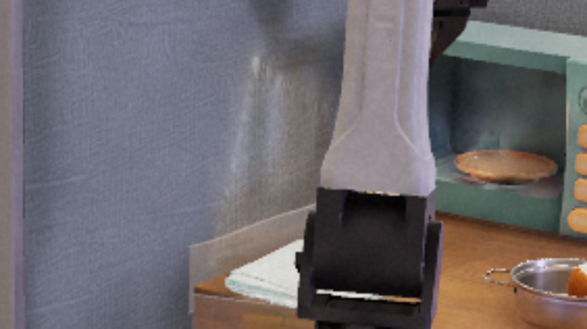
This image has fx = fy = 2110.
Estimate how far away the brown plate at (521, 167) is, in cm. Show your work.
True size: about 8.7 cm
Opposite edges: (458, 167), (557, 167)
Size in the image = 557 - 458 = 99 px
Depth = focal length * true size / size in the image = 2110 * 8.7 / 99 = 185.4 cm
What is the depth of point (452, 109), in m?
1.889
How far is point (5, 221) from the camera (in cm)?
136.1
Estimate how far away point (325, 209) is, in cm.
126.1
